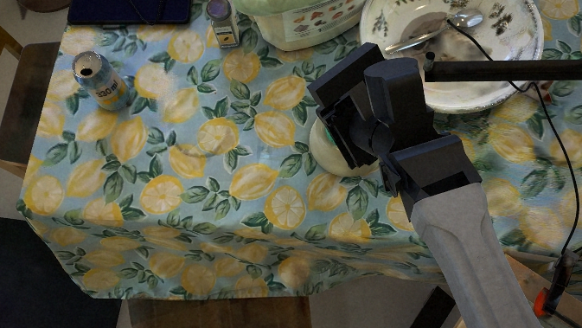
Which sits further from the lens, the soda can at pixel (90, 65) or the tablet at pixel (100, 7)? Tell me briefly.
The tablet is the farther one.
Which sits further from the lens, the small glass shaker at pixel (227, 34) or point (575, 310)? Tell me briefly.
The small glass shaker at pixel (227, 34) is the farther one.
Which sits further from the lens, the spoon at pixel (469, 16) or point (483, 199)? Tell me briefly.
The spoon at pixel (469, 16) is the farther one.
